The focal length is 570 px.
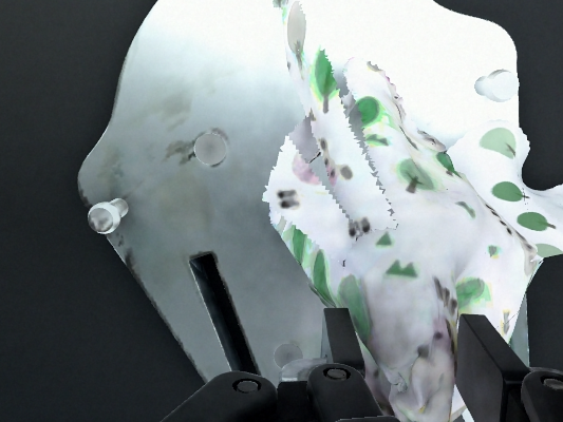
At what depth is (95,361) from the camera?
0.28 metres

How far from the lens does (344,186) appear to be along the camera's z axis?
16.6cm

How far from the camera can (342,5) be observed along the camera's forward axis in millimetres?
225

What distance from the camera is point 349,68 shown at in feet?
0.73

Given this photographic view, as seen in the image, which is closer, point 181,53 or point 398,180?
point 398,180

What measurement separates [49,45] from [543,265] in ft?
0.81

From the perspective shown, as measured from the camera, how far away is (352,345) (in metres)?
0.14

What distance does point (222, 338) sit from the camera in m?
0.26

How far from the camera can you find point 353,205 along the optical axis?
0.16 m

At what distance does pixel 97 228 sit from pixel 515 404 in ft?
0.53

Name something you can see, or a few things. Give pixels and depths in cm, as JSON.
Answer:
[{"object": "white patterned cloth", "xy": [457, 264], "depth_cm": 15.9}]

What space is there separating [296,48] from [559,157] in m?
0.14

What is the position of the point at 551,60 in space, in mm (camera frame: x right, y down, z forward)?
(118, -66, 248)

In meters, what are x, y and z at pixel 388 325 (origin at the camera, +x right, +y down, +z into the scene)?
(0.027, 0.029, 0.145)

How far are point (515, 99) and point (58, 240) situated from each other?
212 millimetres

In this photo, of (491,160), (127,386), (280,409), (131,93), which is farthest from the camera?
(127,386)

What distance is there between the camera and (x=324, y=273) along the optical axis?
173 mm

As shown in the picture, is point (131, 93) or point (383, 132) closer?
point (383, 132)
